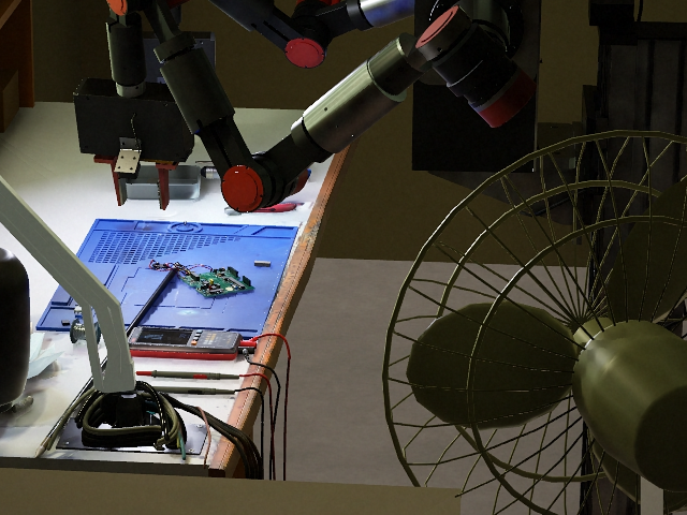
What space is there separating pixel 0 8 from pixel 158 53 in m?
0.99

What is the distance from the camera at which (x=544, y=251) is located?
253.1 cm

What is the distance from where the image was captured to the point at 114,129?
11.684ft

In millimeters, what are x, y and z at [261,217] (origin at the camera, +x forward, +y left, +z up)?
(4145, 120, 59)

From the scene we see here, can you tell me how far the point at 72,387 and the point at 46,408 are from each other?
2.79 inches

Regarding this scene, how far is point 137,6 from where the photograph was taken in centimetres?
346.6

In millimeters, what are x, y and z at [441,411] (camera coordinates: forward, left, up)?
(2599, -90, -141)

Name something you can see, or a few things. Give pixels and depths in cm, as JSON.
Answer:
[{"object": "red-accented multimeter probe", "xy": [218, 374], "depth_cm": 354.5}, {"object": "long black rod", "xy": [147, 307], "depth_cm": 374.9}, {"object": "green circuit board", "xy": [227, 281], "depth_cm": 386.6}]

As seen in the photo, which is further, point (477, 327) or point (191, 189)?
point (191, 189)

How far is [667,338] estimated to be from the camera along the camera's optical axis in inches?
99.07

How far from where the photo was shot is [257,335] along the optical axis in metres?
3.68

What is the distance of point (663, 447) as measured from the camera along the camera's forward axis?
2446 mm

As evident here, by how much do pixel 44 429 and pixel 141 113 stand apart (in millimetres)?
424

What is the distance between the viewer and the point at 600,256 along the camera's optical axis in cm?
377.1

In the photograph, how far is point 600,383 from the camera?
250.4 centimetres

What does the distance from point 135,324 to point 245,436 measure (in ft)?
1.21

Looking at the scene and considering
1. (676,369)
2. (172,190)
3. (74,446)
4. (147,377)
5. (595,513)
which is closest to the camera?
(676,369)

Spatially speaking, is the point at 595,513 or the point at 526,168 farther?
the point at 595,513
